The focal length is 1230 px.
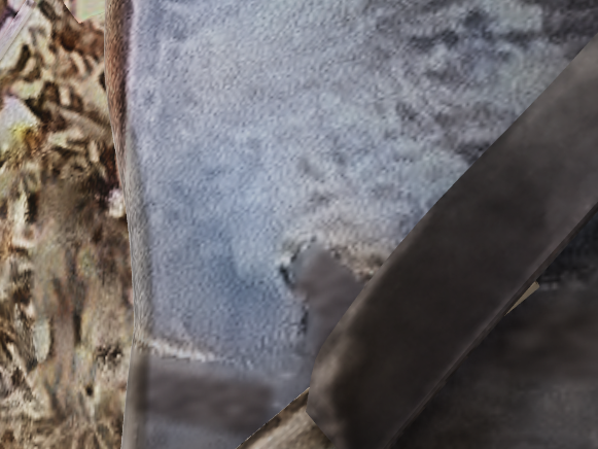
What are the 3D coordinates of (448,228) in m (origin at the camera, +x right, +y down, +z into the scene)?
(0.047, 0.001, 0.384)

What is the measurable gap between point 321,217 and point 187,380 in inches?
2.95

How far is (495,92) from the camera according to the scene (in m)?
0.417

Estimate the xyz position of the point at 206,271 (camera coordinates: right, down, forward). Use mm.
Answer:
(-34, 17, 452)

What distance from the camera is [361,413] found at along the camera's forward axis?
0.375 m

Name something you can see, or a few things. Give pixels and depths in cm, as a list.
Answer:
- dark machete (563, 167): 37.3 cm

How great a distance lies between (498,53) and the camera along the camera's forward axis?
42.3 cm

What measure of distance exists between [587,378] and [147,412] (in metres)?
0.162

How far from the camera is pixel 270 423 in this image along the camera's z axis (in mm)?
396

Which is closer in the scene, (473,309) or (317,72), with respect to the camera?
(473,309)

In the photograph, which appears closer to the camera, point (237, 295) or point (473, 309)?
point (473, 309)

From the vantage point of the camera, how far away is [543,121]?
1.253ft

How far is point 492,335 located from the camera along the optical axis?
38.5cm

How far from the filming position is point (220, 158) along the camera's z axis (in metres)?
0.469

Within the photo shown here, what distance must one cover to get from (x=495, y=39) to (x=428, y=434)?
13.9cm

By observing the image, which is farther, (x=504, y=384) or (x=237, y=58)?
(x=237, y=58)

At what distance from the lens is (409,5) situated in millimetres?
451
